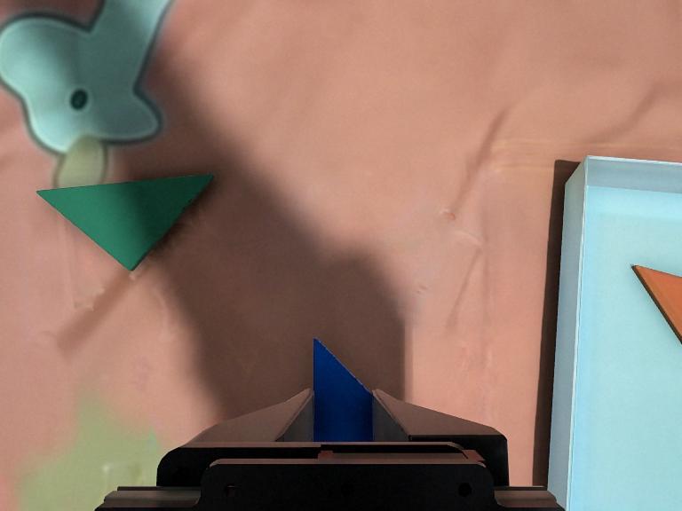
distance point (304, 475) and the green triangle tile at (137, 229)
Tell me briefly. Roughly 17.5 cm.
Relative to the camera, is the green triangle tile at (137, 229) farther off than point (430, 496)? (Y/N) Y
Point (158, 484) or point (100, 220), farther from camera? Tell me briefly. Point (100, 220), it's more distant.
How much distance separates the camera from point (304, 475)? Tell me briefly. The camera is 8.6 cm from point (304, 475).
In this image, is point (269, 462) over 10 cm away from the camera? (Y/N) N
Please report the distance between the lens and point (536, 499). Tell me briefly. Estimated at 8.8 cm.
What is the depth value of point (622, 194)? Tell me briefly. 22.8 cm from the camera.
